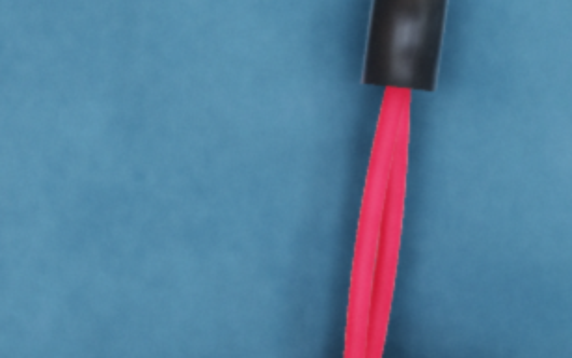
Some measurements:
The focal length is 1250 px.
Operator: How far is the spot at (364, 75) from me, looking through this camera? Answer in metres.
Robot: Looks like 0.193 m.
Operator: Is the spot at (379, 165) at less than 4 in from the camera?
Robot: No
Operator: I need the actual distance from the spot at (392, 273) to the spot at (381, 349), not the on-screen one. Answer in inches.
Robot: About 0.5 in.
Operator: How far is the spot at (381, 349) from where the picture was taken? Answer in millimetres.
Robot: It's about 198 mm away.
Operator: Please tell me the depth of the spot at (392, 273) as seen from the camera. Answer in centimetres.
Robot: Estimated at 19.7 cm.
